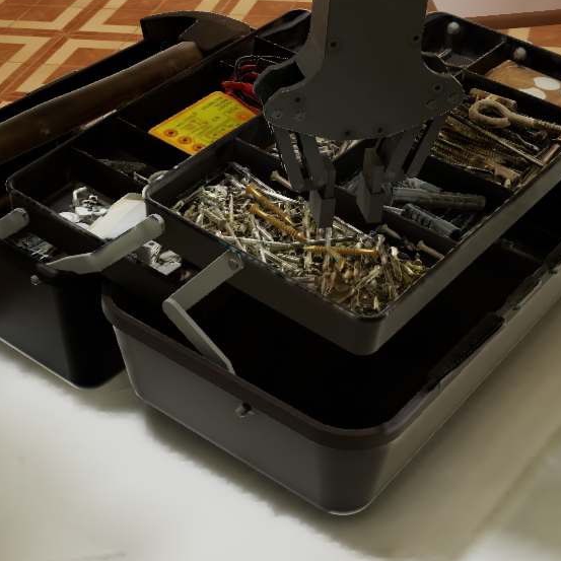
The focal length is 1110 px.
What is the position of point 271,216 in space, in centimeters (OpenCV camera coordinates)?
(-0.5, -3.3, 57.2)

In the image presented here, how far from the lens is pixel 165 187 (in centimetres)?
58.0

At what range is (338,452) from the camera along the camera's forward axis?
551mm

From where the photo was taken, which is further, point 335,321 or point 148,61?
point 148,61

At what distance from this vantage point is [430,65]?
0.50 m

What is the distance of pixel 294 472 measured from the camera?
587 mm

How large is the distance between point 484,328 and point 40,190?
272mm

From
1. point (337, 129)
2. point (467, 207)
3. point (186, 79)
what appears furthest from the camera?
point (186, 79)

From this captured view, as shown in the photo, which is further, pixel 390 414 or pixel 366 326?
pixel 390 414

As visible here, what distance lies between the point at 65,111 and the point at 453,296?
0.29 meters

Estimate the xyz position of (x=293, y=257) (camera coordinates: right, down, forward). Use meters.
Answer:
(0.007, -0.012, 0.556)

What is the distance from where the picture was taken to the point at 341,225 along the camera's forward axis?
1.946ft

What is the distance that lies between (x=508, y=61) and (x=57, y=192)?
0.30 m

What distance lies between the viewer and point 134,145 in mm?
699

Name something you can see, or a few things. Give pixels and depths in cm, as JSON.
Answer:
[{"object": "beige eye hook", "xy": [474, 115], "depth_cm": 65.1}]

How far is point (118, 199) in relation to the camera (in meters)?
0.67

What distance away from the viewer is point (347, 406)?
0.66 metres

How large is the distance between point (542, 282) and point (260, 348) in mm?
175
